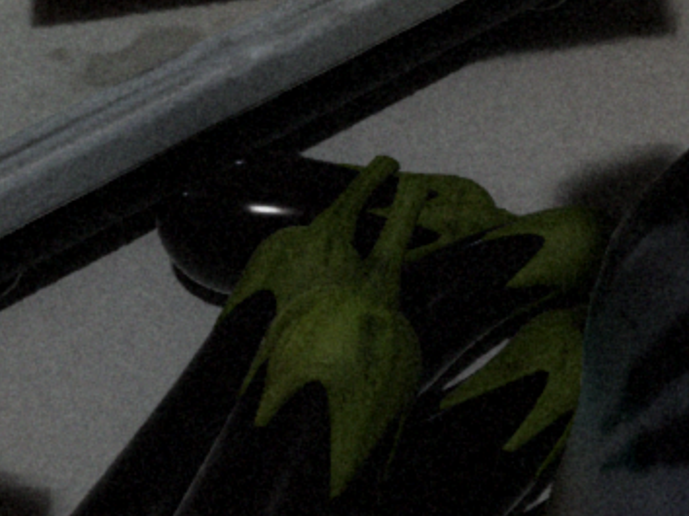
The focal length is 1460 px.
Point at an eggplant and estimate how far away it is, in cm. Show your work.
Pixel: (331, 396)
Edges: (241, 388), (391, 465)
Span in the image = √((391 − 241)² + (465 − 388)²) = 169 px
True span ≈ 5.8 cm
Depth = focal length × true span / span in the image = 1460 × 5.8 / 169 = 50.1 cm
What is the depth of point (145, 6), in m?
0.664
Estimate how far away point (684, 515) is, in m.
0.411
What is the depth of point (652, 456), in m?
0.418
